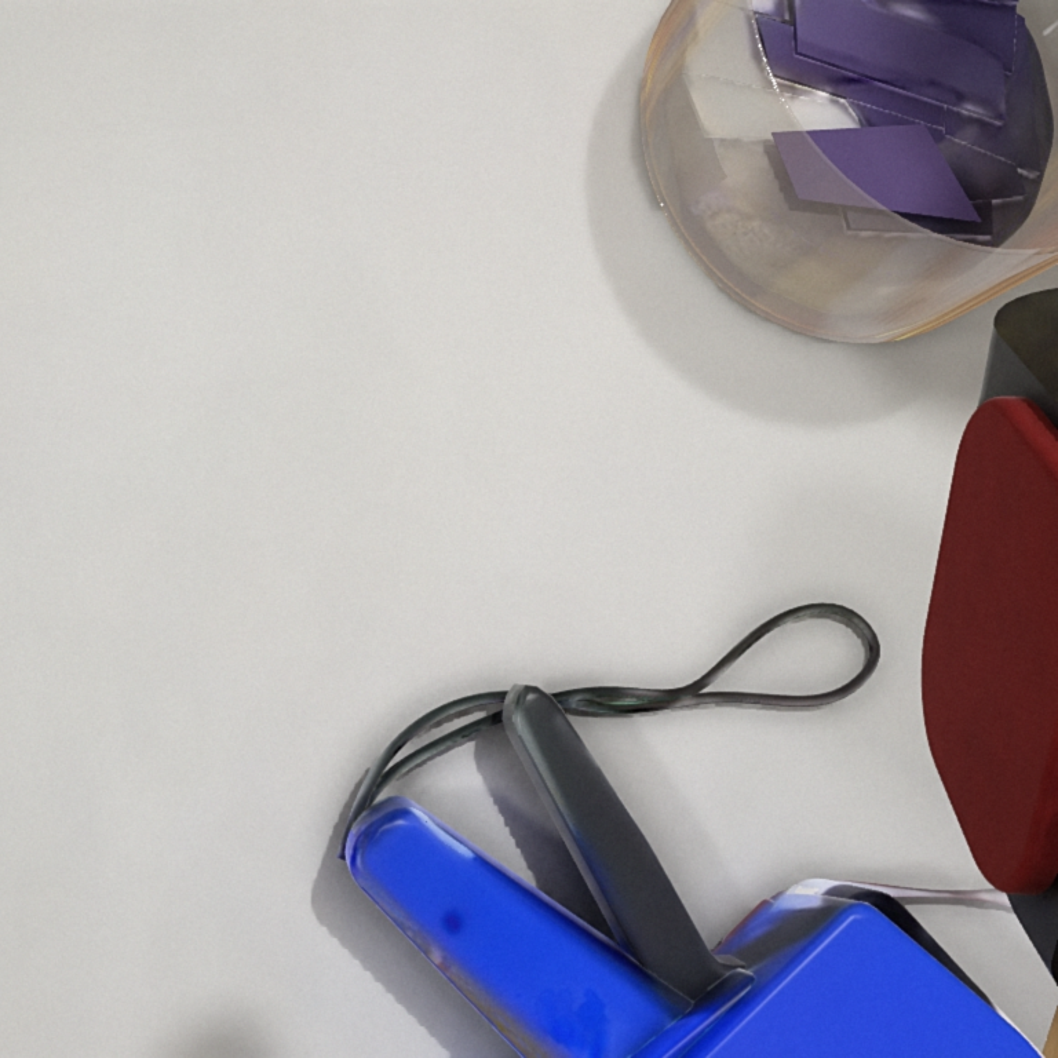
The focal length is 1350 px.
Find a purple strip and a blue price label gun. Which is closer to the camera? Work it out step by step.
Purple strip: pixel (825, 28), depth: about 36.2 cm
Blue price label gun: pixel (839, 947), depth: about 32.2 cm
Comparison: 32.2 < 36.2
Answer: blue price label gun
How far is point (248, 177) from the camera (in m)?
0.361
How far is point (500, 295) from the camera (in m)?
0.371
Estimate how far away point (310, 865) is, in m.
0.342
